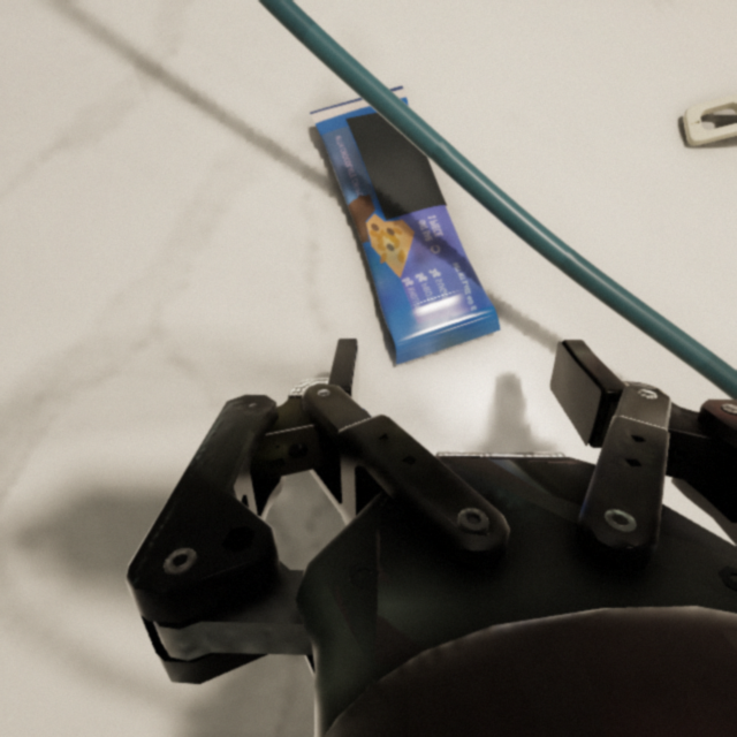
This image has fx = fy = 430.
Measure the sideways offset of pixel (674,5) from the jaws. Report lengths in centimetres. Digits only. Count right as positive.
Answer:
+13.4
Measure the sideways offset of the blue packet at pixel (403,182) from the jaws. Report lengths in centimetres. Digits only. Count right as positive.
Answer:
-1.9
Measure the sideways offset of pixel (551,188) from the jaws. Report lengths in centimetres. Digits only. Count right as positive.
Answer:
+5.7
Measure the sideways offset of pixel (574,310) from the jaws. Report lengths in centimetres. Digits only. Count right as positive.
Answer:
+6.3
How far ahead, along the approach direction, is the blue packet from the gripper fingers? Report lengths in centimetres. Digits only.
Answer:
7.0
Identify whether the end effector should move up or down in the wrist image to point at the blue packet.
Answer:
up
